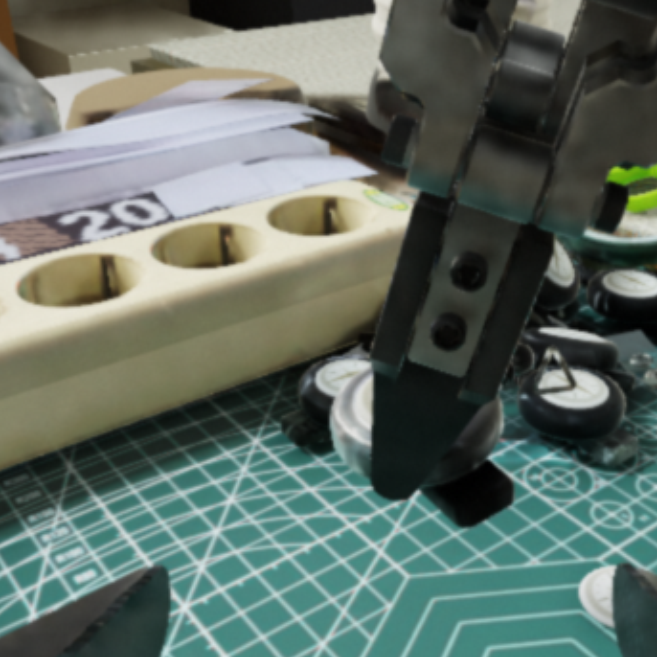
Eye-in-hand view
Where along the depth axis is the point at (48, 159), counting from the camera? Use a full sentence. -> The point at (48, 159) has a depth from the camera of 393 mm.
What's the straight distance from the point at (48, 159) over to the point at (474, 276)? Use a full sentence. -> The actual distance between the point at (48, 159) and the point at (474, 276) is close to 300 mm.
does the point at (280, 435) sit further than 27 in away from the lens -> no
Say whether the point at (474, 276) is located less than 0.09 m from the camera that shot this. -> no
